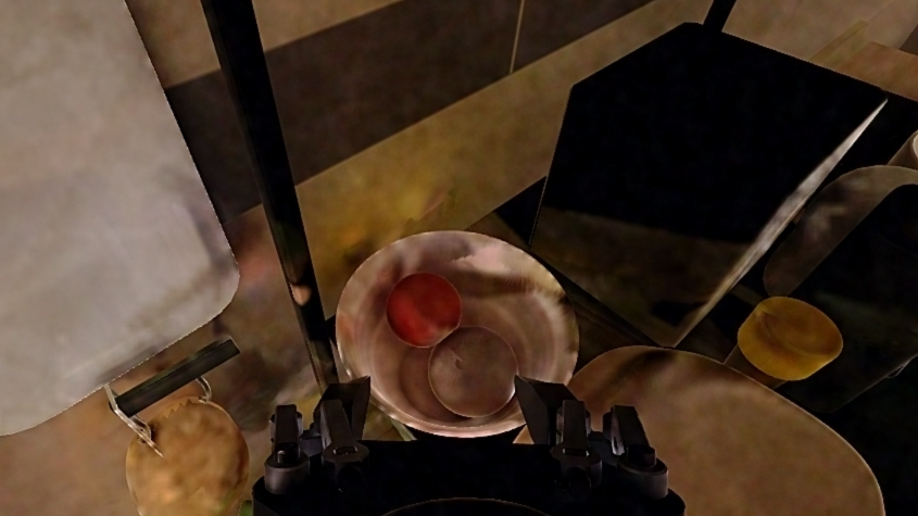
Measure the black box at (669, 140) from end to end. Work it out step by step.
Actual span ≈ 15.2 cm
Edges: (590, 76), (782, 231)
Span in pixels = √((782 - 590)² + (231 - 76)²) = 247 px
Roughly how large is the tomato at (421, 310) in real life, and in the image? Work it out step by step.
Actual span ≈ 4.8 cm
Edges: (396, 336), (450, 282)
Span in pixels = √((450 - 396)² + (336 - 282)²) = 76 px
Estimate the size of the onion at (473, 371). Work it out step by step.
Actual span ≈ 5.3 cm
Edges: (473, 326), (473, 417)
Span in pixels = 417 - 326 = 91 px
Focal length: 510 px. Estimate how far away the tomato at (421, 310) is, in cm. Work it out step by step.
Depth = focal length × actual span / span in pixels = 510 × 4.8 / 76 = 32.2 cm
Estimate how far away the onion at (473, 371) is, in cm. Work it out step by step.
Depth = focal length × actual span / span in pixels = 510 × 5.3 / 91 = 29.7 cm
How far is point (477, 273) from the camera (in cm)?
34.1
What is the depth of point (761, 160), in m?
0.257
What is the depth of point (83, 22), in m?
0.189
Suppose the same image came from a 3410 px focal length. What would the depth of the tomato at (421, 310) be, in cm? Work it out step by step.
Depth = focal length × actual span / span in pixels = 3410 × 4.8 / 76 = 215.4 cm
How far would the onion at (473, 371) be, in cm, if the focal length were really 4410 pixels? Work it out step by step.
Depth = focal length × actual span / span in pixels = 4410 × 5.3 / 91 = 256.8 cm
